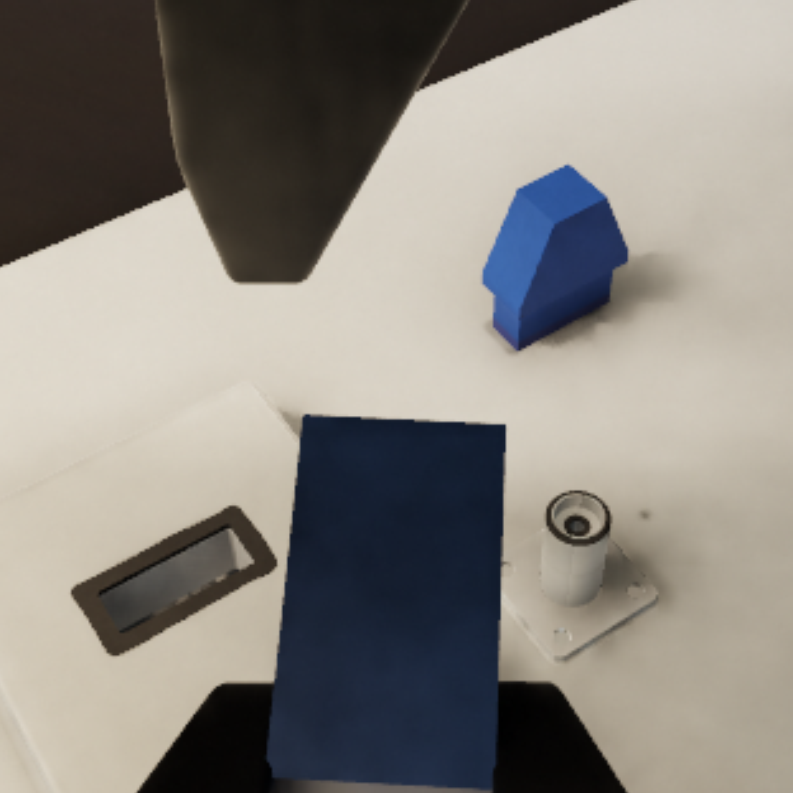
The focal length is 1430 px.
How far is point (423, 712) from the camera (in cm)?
7.5
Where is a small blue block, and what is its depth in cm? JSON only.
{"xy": [550, 268], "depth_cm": 21.0}
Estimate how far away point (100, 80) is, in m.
0.279
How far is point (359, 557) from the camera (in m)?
0.080
